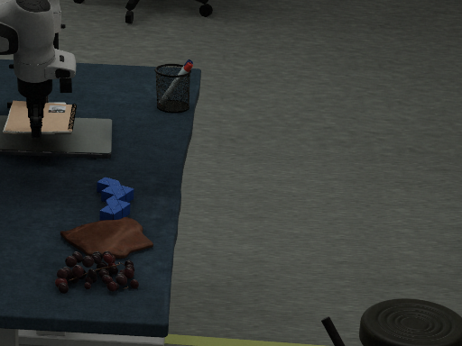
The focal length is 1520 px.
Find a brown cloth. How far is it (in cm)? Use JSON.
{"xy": [87, 234], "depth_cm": 305.1}
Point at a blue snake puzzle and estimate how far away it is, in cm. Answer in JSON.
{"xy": [120, 197], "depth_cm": 319.9}
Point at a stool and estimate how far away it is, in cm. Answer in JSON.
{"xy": [395, 341], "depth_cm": 328.9}
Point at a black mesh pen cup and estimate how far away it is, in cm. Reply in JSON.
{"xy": [170, 104], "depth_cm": 369.3}
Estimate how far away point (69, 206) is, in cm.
321.0
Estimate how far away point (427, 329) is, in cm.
335.2
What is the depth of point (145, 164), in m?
3.421
